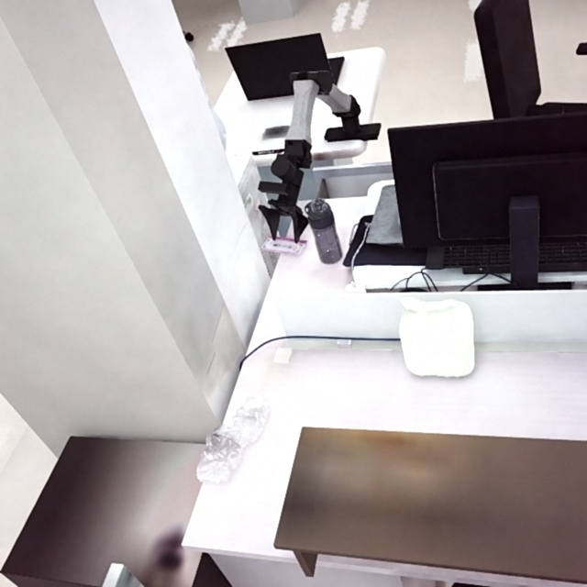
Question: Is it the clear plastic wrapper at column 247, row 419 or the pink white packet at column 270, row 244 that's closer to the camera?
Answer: The clear plastic wrapper.

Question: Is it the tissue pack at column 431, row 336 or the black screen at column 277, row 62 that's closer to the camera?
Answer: The tissue pack.

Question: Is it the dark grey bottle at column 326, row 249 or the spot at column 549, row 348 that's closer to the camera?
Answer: The spot at column 549, row 348.

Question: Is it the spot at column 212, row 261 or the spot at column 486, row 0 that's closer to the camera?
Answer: The spot at column 212, row 261.

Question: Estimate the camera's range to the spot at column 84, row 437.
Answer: Around 177 cm.

